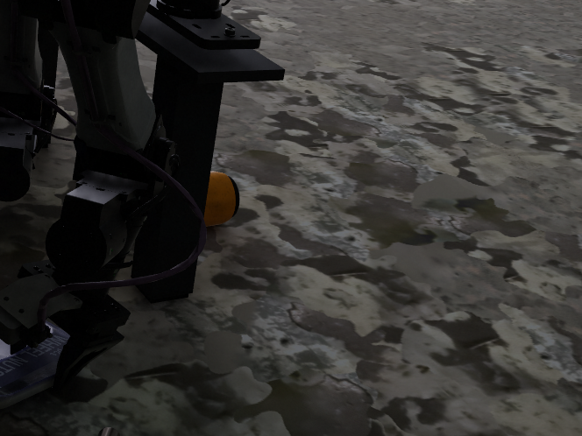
Q: How far back is the point at (327, 51) relative to the point at (293, 410), as seen by the camera?
[A] 220cm
[B] 125cm
[C] 683cm
[D] 387cm
A: B
Q: Estimate the distance between the camera and the point at (315, 355).
[A] 213cm
[B] 68cm
[C] 120cm
[D] 378cm
A: C
Q: So which is further, the point at (391, 369) or the point at (359, 247)?
[A] the point at (359, 247)
[B] the point at (391, 369)
A: A
Q: The point at (391, 369) to the point at (315, 355), how far?
[A] 9cm
[B] 41cm
[C] 19cm
A: A
Q: How far is the point at (450, 120) located from the point at (359, 247)?
[A] 66cm
[B] 274cm
[C] 134cm
A: A
